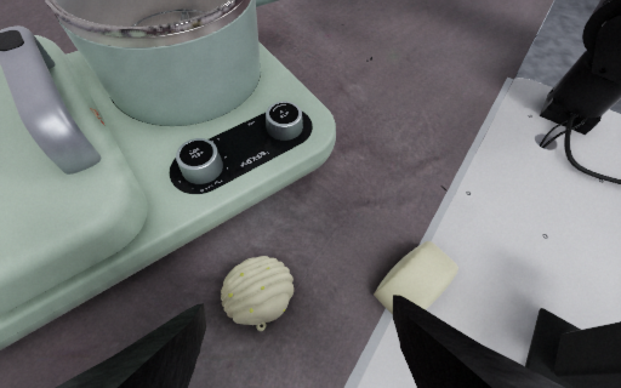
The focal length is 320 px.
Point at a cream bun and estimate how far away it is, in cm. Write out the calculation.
Location: (260, 292)
Edges: (231, 317), (283, 265)
Apparent size = √((283 - 231)² + (317 - 265)²) = 74 px
Physical size ≈ 5.6 cm
Depth = focal length · physical size / apparent size = 320 · 5.6 / 74 = 24.2 cm
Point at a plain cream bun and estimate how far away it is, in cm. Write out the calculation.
Location: (423, 269)
Edges: (387, 310), (445, 252)
Apparent size = √((445 - 387)² + (310 - 252)²) = 82 px
Physical size ≈ 6.7 cm
Depth = focal length · physical size / apparent size = 320 · 6.7 / 82 = 26.1 cm
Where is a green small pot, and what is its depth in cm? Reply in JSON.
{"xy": [227, 57], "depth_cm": 26.0}
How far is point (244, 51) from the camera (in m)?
0.274
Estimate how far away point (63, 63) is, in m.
0.285
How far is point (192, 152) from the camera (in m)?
0.253
